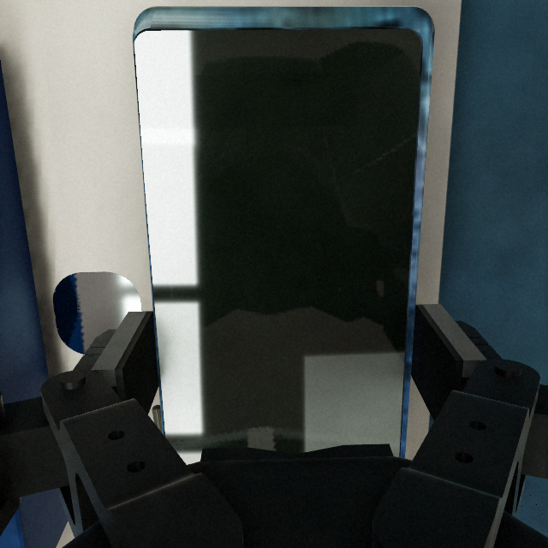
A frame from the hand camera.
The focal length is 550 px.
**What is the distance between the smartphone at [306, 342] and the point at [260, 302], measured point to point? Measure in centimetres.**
1.7 cm.

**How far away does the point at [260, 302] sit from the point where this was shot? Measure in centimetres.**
14.8 cm.

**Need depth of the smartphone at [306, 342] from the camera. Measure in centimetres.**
15.2 cm.

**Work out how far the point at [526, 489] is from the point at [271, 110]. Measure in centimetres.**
18.0 cm.

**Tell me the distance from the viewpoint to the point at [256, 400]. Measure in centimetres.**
15.7 cm.

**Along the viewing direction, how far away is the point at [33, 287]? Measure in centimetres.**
17.3 cm.

